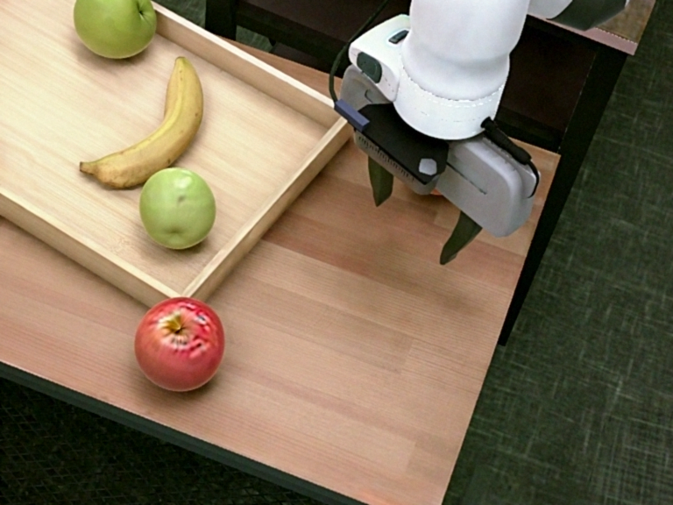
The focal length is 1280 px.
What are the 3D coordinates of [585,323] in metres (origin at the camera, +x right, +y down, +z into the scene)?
(0.351, 0.099, 1.798)

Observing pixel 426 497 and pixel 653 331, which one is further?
pixel 653 331

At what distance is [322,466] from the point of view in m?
1.079

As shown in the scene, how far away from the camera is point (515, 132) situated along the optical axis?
1469 millimetres

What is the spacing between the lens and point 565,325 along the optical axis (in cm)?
179.1

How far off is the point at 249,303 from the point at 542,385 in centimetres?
67.8

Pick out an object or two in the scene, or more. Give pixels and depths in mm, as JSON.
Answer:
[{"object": "yellow banana", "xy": [184, 98], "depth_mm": 1254}, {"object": "red apple", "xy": [167, 352], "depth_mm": 1049}]

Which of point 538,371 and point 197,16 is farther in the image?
point 197,16

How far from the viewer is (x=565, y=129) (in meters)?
1.451

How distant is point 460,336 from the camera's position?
3.852ft

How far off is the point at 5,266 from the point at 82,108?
0.662 ft

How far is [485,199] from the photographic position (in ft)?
3.494

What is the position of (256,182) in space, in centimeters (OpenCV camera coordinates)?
(-7.8, -6.8, 124.9)

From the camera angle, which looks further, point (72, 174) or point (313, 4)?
point (313, 4)

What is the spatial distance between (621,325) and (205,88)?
77.5 cm

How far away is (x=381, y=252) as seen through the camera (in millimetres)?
1220

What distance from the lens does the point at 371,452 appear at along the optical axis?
1092 mm

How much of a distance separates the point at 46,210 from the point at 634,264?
3.213ft
